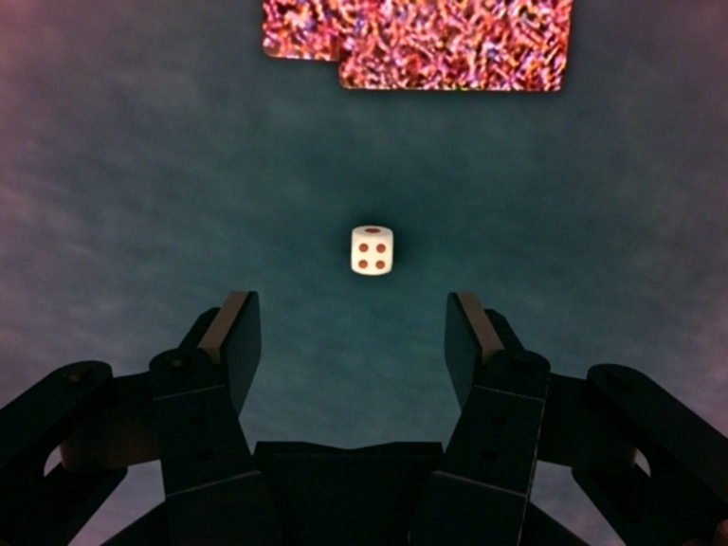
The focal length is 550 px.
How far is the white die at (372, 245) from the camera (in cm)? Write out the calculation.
Actual size ~ 2.2 cm
Edge pixels: (372, 225), (372, 274)
Size in pixels = 274 - 225 = 49 px
Distance from the camera = focal length * actual size / size in pixels = 550 * 2.2 / 49 = 24.7 cm
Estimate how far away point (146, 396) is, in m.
0.110
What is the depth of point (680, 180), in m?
0.231
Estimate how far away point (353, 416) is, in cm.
27.4
